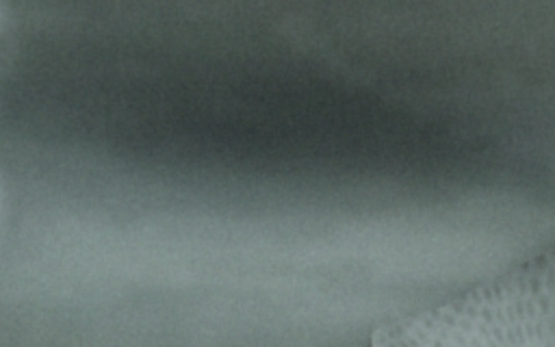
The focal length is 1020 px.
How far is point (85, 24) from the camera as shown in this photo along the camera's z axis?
67mm

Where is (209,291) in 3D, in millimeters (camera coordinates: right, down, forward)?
(-7, 12, 104)

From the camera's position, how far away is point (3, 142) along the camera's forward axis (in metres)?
0.080

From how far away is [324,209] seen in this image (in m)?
0.083

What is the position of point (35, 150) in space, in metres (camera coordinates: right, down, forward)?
(-0.019, -0.002, 0.080)

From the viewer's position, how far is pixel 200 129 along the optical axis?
2.95 inches

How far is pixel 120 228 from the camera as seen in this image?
0.091 meters

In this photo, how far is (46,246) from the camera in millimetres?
97

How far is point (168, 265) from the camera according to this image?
9.8cm

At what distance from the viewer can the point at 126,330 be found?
121 millimetres

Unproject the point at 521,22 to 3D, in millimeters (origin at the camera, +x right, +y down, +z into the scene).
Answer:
(14, -9, 63)

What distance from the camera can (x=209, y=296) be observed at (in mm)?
105

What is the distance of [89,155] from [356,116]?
0.022 m
